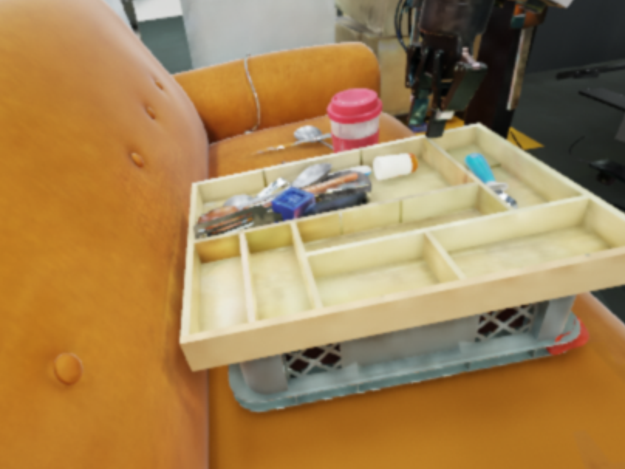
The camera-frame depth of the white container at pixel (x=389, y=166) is 57.7 centimetres.
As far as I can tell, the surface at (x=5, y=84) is 37.2 centimetres from the camera.
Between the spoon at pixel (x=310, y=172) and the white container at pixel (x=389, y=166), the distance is 11.1 centimetres.
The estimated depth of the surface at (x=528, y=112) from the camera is 214.6 centimetres.
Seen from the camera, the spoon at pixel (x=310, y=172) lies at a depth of 58.6 centimetres.
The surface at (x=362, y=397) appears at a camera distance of 46.8 centimetres.
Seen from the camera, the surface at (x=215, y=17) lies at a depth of 111.3 centimetres.
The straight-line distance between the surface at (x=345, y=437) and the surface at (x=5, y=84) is 52.0 centimetres.
